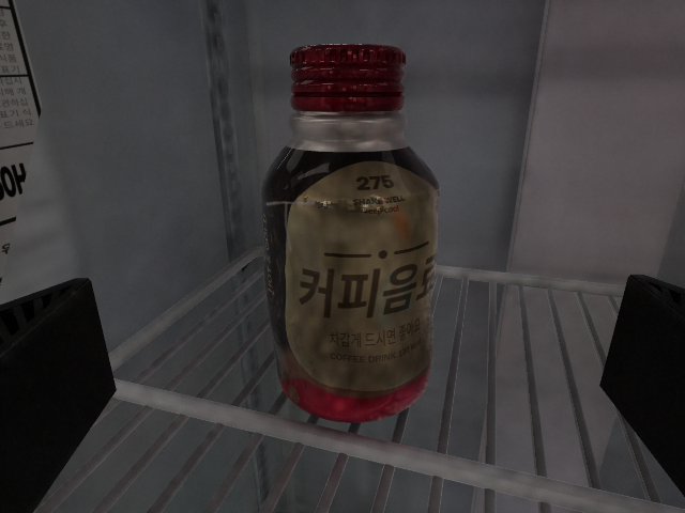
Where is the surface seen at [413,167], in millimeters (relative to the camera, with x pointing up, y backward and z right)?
(29, -144, 23)

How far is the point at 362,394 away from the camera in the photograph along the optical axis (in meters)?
0.156

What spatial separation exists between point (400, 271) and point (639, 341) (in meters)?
0.072

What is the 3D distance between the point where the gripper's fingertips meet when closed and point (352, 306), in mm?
36

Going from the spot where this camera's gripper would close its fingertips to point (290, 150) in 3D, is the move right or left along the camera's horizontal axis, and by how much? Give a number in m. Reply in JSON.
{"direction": "left", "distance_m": 0.020}

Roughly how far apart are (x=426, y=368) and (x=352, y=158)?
0.083 metres

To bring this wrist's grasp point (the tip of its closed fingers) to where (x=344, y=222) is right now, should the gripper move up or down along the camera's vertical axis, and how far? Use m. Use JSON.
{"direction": "up", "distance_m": 0.018}

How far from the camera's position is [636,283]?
0.082 m

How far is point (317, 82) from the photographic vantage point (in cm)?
13.5

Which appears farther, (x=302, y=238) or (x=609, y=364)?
(x=302, y=238)

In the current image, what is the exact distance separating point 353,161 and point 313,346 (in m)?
0.064

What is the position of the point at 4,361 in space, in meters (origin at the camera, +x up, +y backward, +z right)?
(-0.015, -0.062, -0.047)

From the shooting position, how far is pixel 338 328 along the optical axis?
149 millimetres

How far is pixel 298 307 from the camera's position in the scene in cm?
15.2

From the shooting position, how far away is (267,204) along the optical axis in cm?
14.8

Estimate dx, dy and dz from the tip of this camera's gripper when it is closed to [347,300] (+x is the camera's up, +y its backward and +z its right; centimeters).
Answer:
(-0.7, -3.4, -0.2)

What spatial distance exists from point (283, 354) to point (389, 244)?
64 mm

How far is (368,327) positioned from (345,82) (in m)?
0.077

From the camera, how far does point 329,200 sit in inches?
5.23

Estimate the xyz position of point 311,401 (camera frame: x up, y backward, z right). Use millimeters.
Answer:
(-54, -166, -11)

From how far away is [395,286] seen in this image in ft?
0.474

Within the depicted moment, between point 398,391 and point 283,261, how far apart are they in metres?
0.061

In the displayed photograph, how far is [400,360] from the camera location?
15.5 cm

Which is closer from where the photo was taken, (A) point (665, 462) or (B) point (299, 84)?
(A) point (665, 462)

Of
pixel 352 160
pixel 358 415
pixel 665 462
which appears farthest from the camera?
pixel 358 415

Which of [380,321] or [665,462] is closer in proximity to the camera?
[665,462]

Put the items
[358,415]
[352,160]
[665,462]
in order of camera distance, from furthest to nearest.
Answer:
[358,415] > [352,160] > [665,462]
